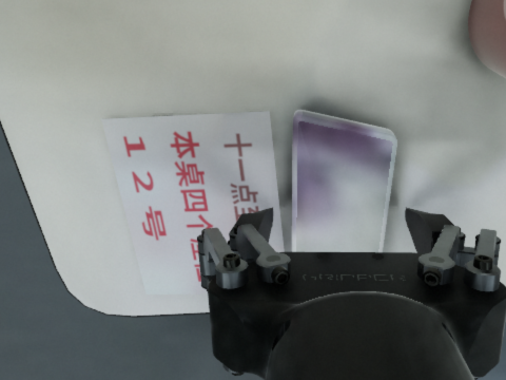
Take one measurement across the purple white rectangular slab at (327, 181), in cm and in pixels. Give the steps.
Real span: about 5.6 cm
Edges: (292, 181), (392, 181)
Apparent span = 392 - 292 = 100 px
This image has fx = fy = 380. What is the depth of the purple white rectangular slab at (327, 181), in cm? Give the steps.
Depth = focal length * real span / apparent span = 380 * 5.6 / 100 = 21.3 cm
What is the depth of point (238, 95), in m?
0.208
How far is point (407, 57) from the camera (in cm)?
19.6
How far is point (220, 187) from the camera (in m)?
0.230
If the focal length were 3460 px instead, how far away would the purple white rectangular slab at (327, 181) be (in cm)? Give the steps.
Depth = focal length * real span / apparent span = 3460 * 5.6 / 100 = 193.8 cm
